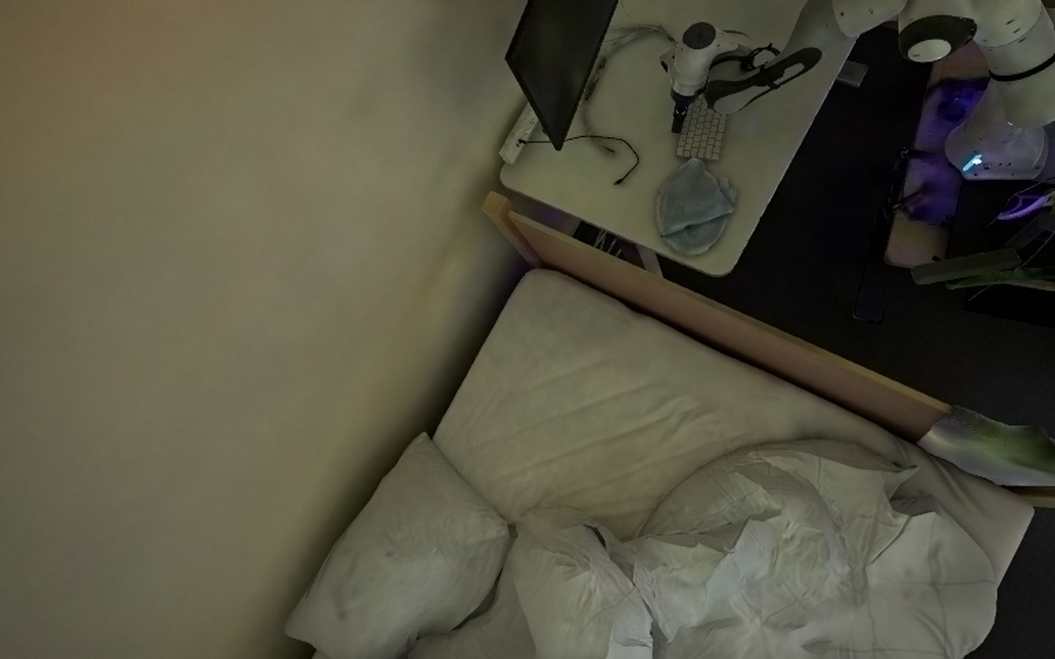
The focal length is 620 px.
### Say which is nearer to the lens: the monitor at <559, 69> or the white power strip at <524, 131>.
monitor

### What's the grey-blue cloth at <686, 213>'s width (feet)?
0.7

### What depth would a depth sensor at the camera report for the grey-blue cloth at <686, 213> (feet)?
5.3

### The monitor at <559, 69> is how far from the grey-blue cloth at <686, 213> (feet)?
1.6

